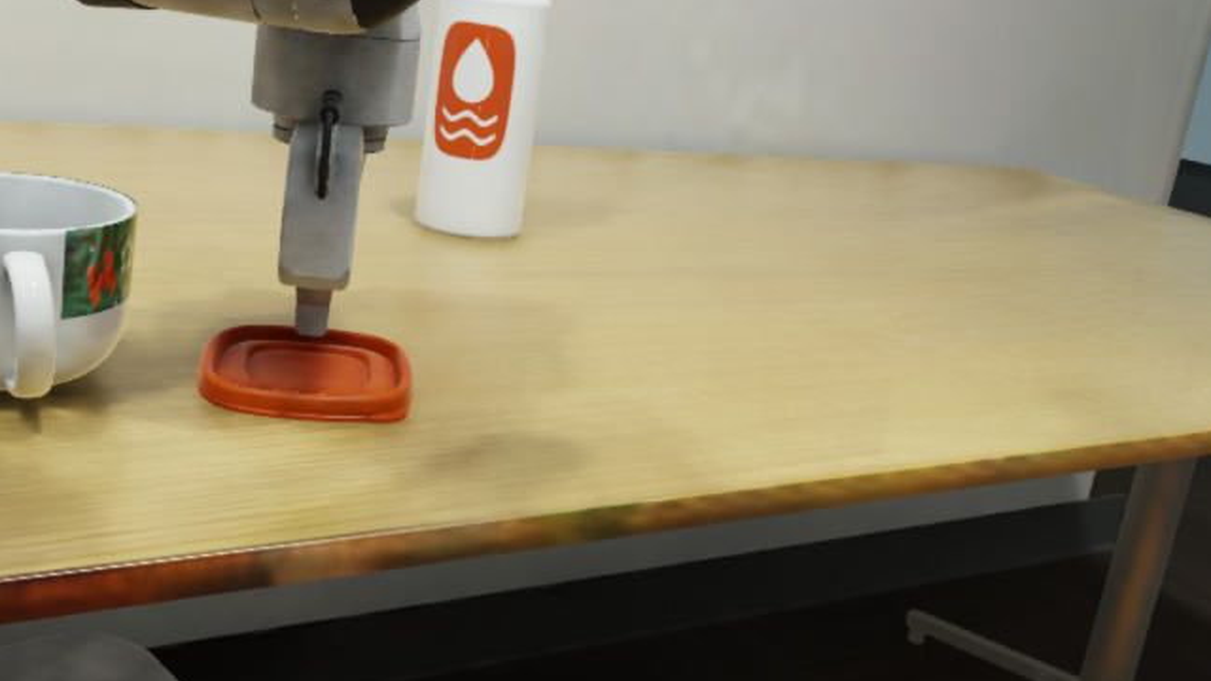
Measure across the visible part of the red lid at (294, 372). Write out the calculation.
Actual size ≈ 10.9 cm
Endpoints: (200, 365), (412, 382)
Apparent size = √((412 − 200)² + (382 − 365)²) = 213 px
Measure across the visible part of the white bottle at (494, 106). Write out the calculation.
Actual size ≈ 8.9 cm
Endpoints: (429, 98), (537, 112)
Apparent size = √((537 − 429)² + (112 − 98)²) = 109 px
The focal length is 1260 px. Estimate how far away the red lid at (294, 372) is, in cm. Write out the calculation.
Depth = focal length × actual size ÷ apparent size = 1260 × 10.9 ÷ 213 = 64.5 cm
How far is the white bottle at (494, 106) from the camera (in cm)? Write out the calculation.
Depth = focal length × actual size ÷ apparent size = 1260 × 8.9 ÷ 109 = 102.9 cm
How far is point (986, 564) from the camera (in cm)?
228.5
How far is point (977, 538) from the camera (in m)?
2.249
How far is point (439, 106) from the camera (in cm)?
103.1
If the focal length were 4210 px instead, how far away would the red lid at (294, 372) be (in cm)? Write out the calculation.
Depth = focal length × actual size ÷ apparent size = 4210 × 10.9 ÷ 213 = 215.4 cm
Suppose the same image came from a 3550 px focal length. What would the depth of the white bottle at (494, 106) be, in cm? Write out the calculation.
Depth = focal length × actual size ÷ apparent size = 3550 × 8.9 ÷ 109 = 289.9 cm
